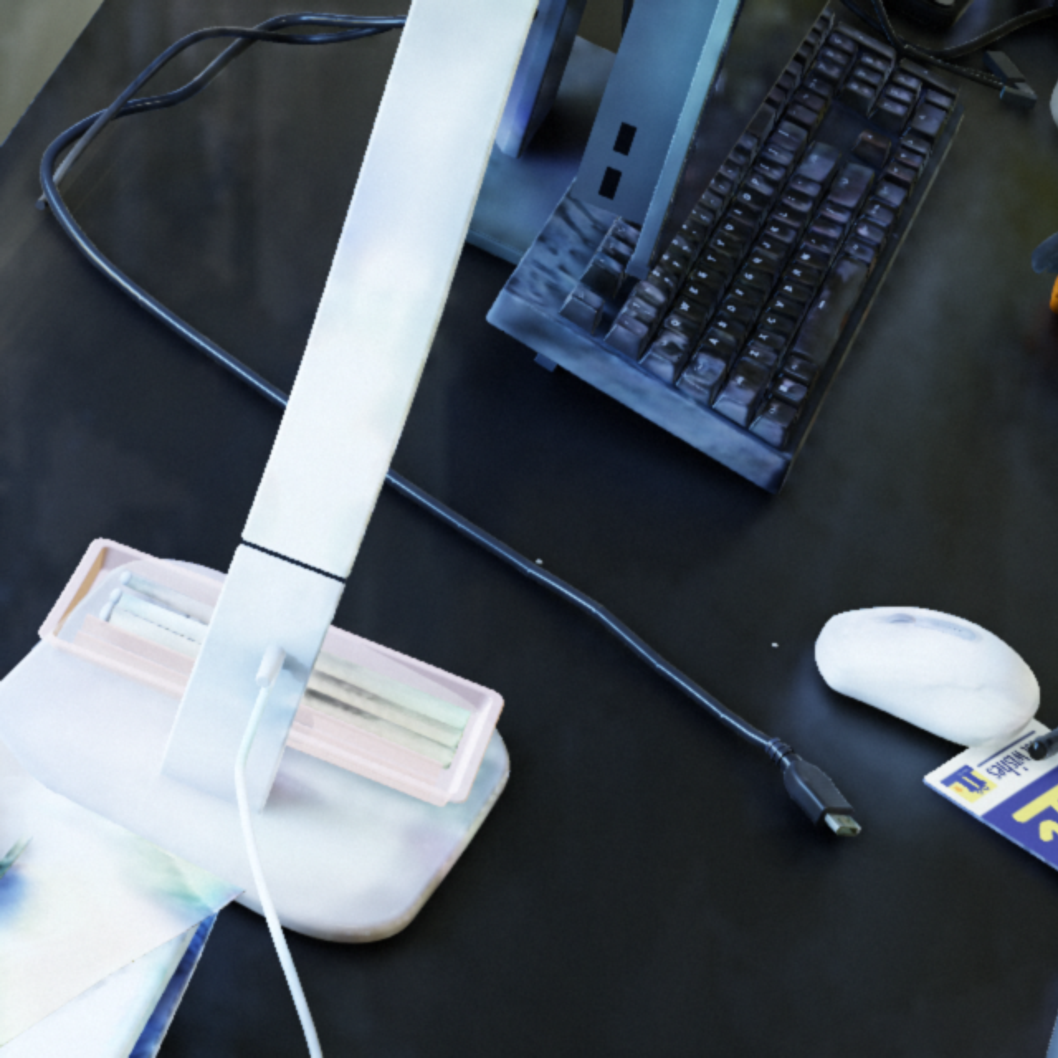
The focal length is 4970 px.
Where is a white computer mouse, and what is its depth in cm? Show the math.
Position in the image: (923, 663)
Edges: (826, 623), (1034, 714)
Size in the image = √((1034 - 826)² + (714 - 623)²) = 227 px
Physical size ≈ 9.7 cm
Distance = focal length × physical size / size in the image = 4970 × 9.7 / 227 = 212.4 cm
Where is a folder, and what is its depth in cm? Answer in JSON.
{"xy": [96, 1034], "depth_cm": 165.0}
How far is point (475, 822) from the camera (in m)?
1.91
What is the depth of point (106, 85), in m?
2.31
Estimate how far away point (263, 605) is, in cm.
180.0
